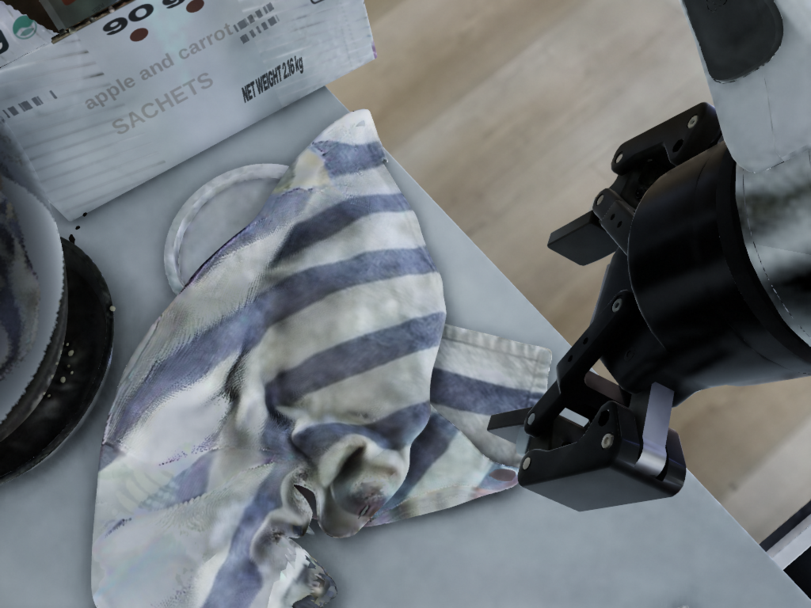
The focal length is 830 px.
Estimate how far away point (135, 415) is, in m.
0.472
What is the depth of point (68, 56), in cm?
47.6
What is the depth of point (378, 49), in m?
1.392
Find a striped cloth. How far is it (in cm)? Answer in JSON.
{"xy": [204, 436], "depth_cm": 45.2}
